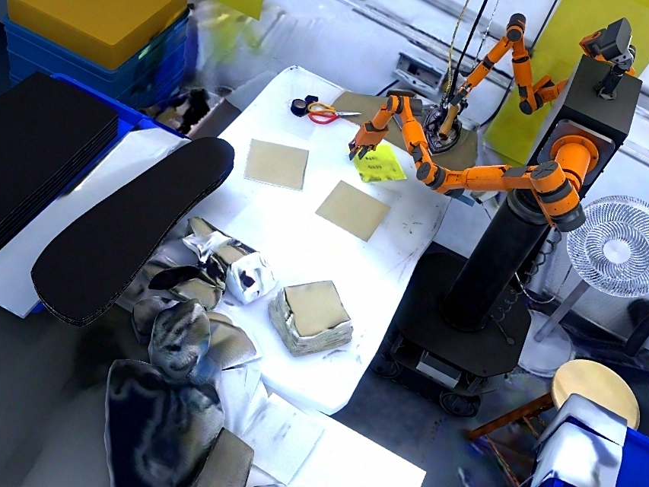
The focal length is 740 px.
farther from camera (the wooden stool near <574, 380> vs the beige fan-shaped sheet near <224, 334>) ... wooden stool
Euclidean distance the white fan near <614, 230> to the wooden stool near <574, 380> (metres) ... 0.54
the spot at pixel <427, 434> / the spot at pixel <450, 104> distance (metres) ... 1.25
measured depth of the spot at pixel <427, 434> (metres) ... 2.84
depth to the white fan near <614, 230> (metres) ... 2.59
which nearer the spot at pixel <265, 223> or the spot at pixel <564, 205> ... spot at pixel <564, 205>
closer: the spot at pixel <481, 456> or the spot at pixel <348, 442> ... spot at pixel <348, 442>
